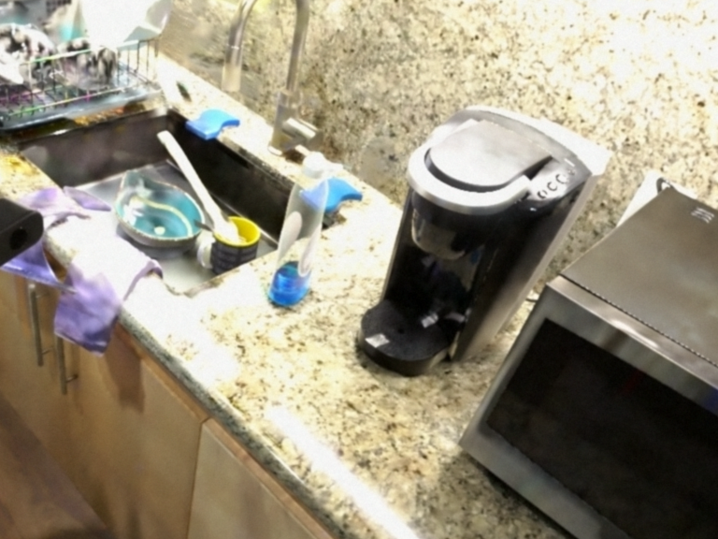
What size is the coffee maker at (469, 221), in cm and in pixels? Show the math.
Real size ≈ 29.3 cm
Opposite edges: (421, 310), (523, 124)
Apparent size = √((523 − 421)² + (310 − 124)²) = 212 px
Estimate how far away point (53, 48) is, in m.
1.306
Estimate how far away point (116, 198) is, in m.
1.295
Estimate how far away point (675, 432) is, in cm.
63.5
